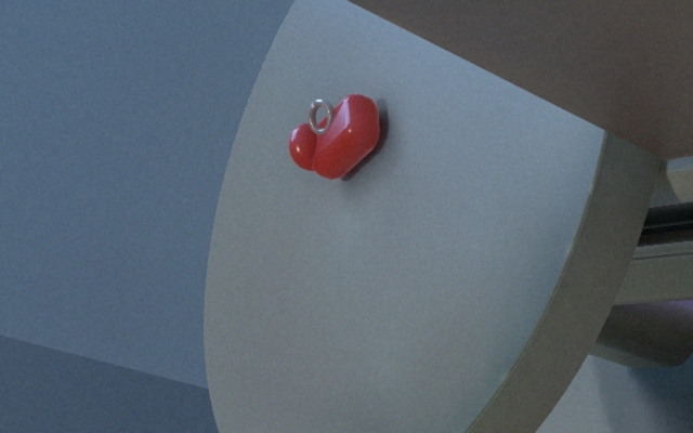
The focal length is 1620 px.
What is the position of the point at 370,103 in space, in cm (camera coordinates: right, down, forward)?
(0.6, -2.9, 41.9)

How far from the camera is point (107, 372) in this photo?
1.853 metres

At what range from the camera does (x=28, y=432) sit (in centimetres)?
179.9

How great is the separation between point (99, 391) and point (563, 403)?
1.328m

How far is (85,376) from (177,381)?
115 mm

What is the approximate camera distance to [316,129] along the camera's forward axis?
426mm

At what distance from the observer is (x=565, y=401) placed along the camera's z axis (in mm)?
574

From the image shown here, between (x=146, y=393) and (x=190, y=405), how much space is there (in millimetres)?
57

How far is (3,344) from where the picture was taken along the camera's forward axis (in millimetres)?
1794

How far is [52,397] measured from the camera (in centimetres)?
181.7

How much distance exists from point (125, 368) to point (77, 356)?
0.060 meters

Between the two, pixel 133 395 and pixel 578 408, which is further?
pixel 133 395

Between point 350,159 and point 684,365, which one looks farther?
point 684,365

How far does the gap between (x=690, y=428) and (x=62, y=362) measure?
138.3cm

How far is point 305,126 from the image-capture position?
0.429 meters

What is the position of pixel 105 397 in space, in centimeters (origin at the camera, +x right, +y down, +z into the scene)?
(-27.6, 20.8, 184.9)

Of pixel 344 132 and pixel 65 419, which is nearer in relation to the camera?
pixel 344 132

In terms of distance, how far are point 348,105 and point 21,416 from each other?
144.7 cm

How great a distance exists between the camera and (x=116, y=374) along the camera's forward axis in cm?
185.9

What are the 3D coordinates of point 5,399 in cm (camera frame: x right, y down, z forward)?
(-37.7, 20.3, 178.9)

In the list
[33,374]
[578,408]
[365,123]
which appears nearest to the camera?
[365,123]

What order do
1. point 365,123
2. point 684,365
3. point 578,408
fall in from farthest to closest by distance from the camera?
point 578,408 → point 684,365 → point 365,123

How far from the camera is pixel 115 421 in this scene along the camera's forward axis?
1853 millimetres
